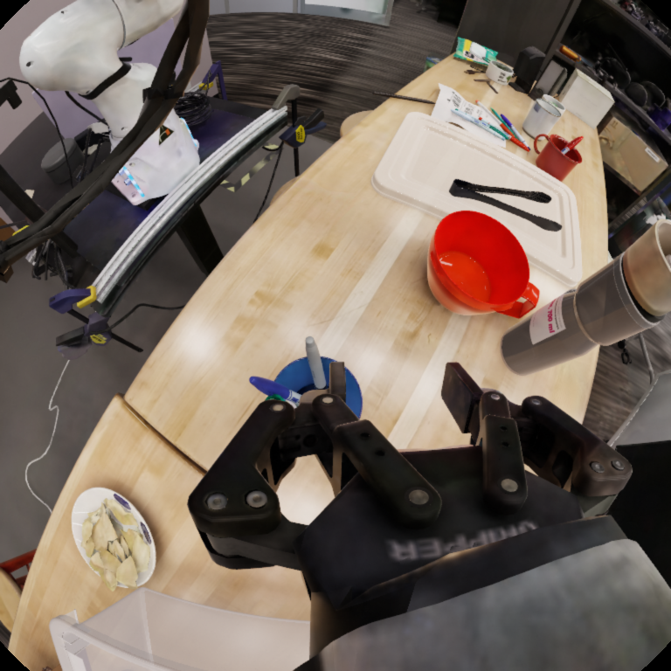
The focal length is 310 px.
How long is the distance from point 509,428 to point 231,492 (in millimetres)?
87

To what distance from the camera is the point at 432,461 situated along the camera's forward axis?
0.086 metres

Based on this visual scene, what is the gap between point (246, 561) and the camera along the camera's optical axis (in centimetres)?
6.9

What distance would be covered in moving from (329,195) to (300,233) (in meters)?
0.087

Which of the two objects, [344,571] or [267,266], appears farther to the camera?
[267,266]

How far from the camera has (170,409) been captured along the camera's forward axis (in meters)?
0.343

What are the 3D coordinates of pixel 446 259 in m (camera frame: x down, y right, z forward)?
(-0.110, 0.161, 0.424)

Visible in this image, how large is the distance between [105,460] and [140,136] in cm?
41.6

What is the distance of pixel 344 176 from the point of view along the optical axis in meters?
0.467

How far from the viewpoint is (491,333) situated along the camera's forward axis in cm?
39.9

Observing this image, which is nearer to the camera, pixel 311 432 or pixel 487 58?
pixel 311 432

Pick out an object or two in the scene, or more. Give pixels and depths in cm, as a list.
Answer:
- red bowl [477,277]: 41.8 cm
- white box [583,101]: 61.5 cm
- grey bottle [547,337]: 28.8 cm
- tortilla chip [140,559]: 26.0 cm

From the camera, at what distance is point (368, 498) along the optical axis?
0.073 m

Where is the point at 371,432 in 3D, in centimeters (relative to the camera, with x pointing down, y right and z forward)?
(2.9, 1.1, 9.1)

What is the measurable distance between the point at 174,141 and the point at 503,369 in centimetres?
62.9

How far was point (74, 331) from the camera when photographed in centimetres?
45.6

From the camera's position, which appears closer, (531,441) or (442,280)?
(531,441)

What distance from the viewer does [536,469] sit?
10.4 centimetres
